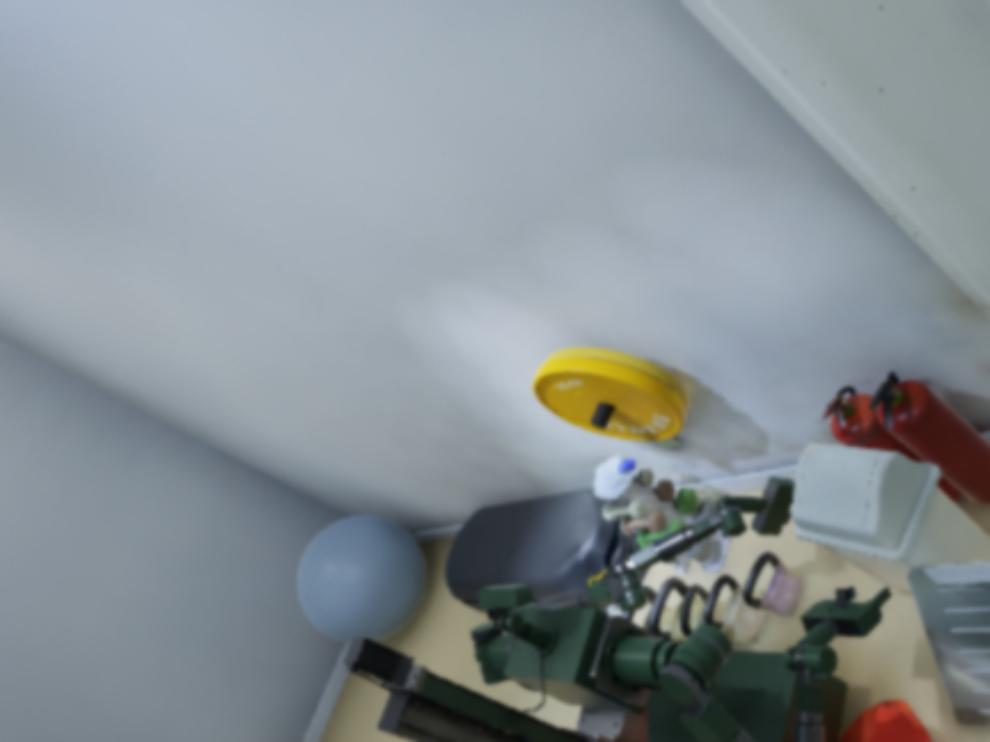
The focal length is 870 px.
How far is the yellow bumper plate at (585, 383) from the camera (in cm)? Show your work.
Physical size ≈ 42.2 cm
Edges: (534, 380), (684, 418)
Apparent size = √((684 − 534)² + (418 − 380)²) = 155 px
Distance = focal length × physical size ÷ apparent size = 870 × 42.2 ÷ 155 = 236.9 cm
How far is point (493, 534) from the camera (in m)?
3.457
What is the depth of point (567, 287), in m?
2.159
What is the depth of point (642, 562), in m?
2.297
